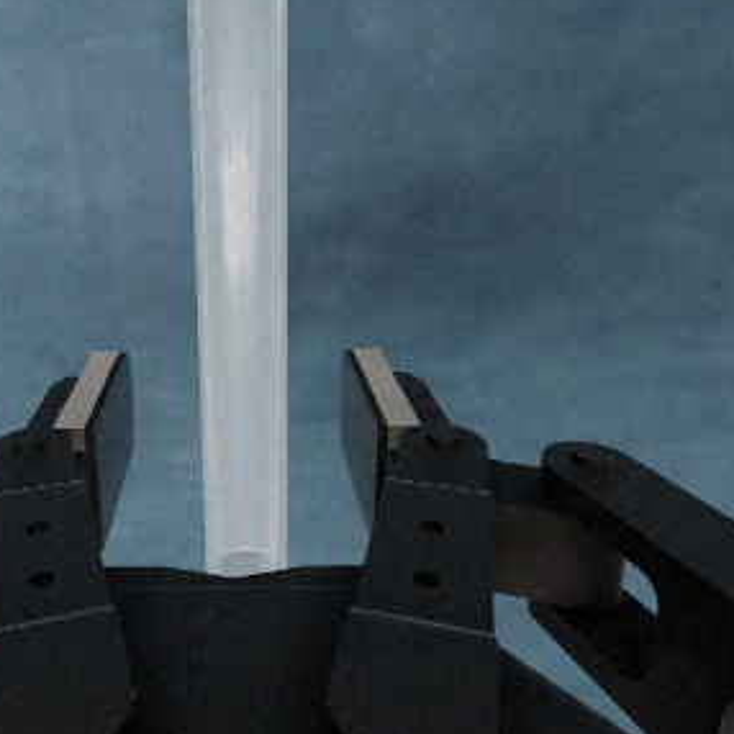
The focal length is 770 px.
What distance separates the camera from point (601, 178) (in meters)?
0.192

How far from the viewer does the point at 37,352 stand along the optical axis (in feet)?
0.605

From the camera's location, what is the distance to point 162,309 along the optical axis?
0.609 ft

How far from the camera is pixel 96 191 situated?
172 mm

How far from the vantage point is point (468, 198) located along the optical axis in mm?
188

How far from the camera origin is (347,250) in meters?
0.188

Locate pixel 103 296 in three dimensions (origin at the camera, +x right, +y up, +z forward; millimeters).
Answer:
(-66, 18, 182)

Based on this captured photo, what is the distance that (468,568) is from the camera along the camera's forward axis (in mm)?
80

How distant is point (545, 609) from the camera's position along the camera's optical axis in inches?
4.62

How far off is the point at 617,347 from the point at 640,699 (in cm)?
11.8

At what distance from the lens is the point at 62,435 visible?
0.110 m

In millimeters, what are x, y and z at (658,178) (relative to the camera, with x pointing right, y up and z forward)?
(65, 45, 194)

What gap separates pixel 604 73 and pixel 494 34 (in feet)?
0.087

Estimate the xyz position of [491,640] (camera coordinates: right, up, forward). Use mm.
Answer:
(9, -22, 68)
